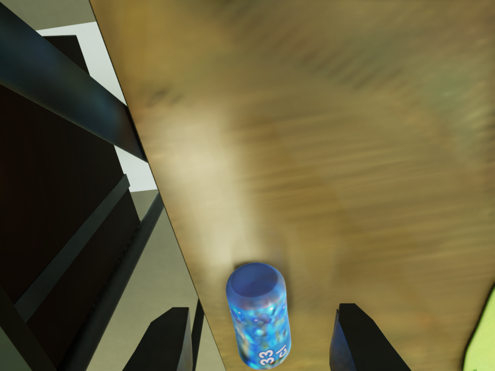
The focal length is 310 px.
Input: Left or right of the claw is the spot at pixel 208,116?
Output: Left
Input: is the spot at pixel 207,58 left of the jaws
Output: Yes
Input: How far is the spot at pixel 480,299 from the end effector fingertips?
Output: 9.4 cm
Input: From the gripper's perspective, how far above or below its aim is the spot at pixel 207,58?
Output: 8.7 cm up
Input: I'd like to know the vertical offset, gripper frame, from my fingers' line to the spot at pixel 208,116.
Output: 7.1 cm up
Input: Is the spot at pixel 207,58 still farther away than 3 cm along the line the tool tip is pointing?
Output: No
